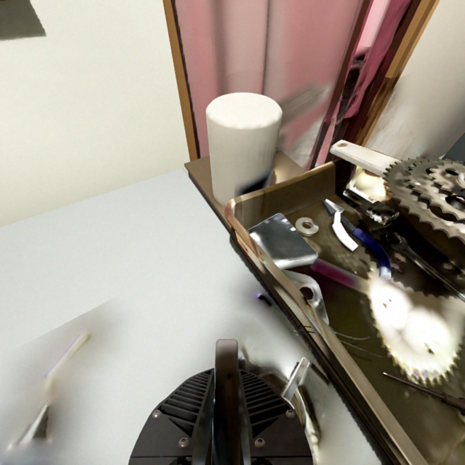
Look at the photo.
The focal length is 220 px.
Euclidean distance to the off-white cylinder at (247, 158) from fingertips: 274 millimeters
forward distance from the gripper tips along the tool axis to the silver wrench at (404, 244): 202 millimeters
the silver wrench side relative to gripper (left/right): right
sideways and up-down TCP shift to the chainring crankset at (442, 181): right 230 millimeters; up 164 millimeters
the ribbed metal cylinder at (379, 211) from fingertips, gripper axes: right 246 millimeters; up 156 millimeters; forward 210 millimeters
the chainring crankset along-axis offset from the jaw tips: 83 millimeters
